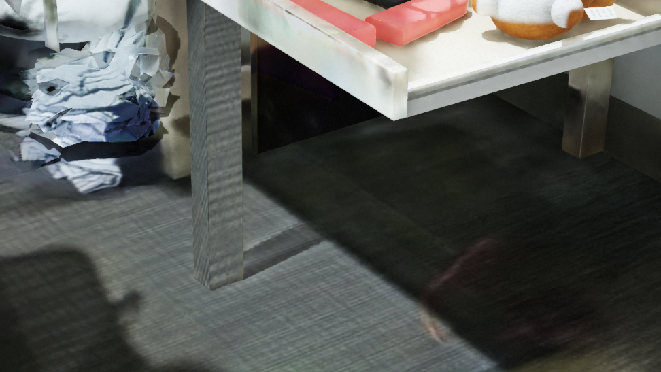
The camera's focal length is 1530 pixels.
How far does the camera sit from the point at (x=316, y=314)? Write numbers in words.

two hundred fifteen centimetres

Ranking the point at (x=477, y=360) and the point at (x=104, y=90) by distance from the camera, which comes out farther?

the point at (x=104, y=90)

Would the point at (x=485, y=161) be farther from the viewpoint than the point at (x=416, y=81)? Reply YES or NO.

YES

distance camera the point at (x=570, y=190)
Write numbers in words.

two hundred forty-nine centimetres

